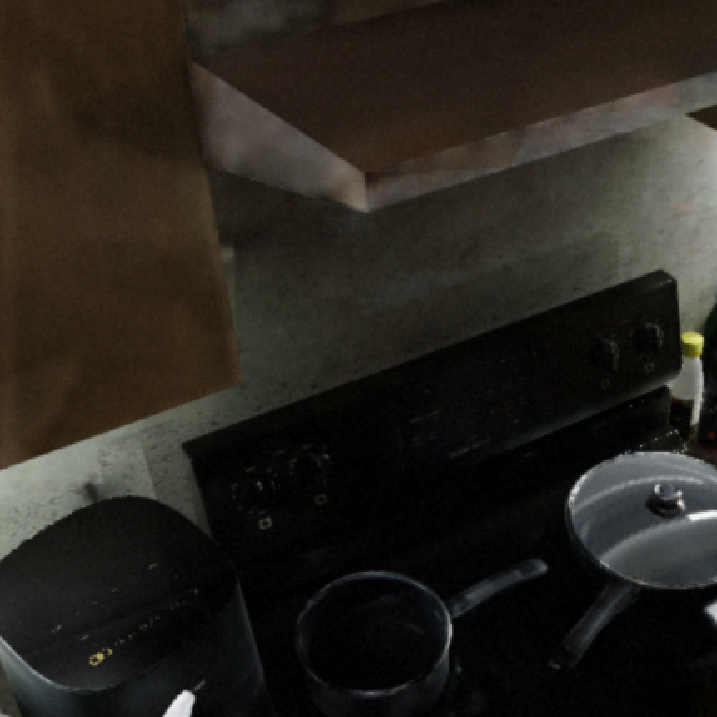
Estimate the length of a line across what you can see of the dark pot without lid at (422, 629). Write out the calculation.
Actual span ≈ 15.8 cm
Opposite edges: (419, 582), (428, 708)
Span in the image = √((428 - 419)² + (708 - 582)²) = 126 px
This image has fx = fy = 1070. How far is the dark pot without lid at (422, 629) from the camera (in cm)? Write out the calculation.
Distance = focal length × actual span / span in the image = 1070 × 15.8 / 126 = 134.2 cm
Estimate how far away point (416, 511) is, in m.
1.52
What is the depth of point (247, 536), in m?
1.36
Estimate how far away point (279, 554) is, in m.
1.43
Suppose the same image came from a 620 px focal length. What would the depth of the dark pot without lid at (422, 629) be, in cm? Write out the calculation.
Distance = focal length × actual span / span in the image = 620 × 15.8 / 126 = 77.7 cm
